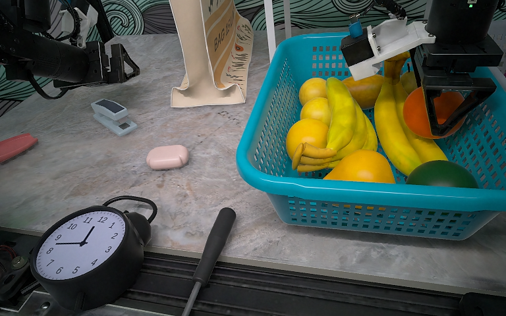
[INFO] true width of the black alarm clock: 4.2 in
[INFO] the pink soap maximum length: 2.4 in
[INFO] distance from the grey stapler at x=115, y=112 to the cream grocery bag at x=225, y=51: 10.5 in
